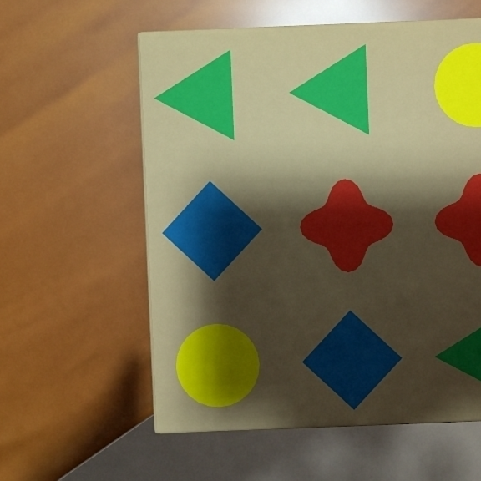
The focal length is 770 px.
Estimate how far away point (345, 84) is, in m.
0.104
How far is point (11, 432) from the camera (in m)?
0.160
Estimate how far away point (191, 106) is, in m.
0.104
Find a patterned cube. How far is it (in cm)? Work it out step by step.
Pixel: (329, 243)
Opposite edges: (338, 23), (354, 425)
Apparent size = sqrt((354 - 338)**2 + (425 - 23)**2) = 402 px
Actual size ~ 5.5 cm
Distance = focal length * actual size / apparent size = 770 * 5.5 / 402 = 10.5 cm
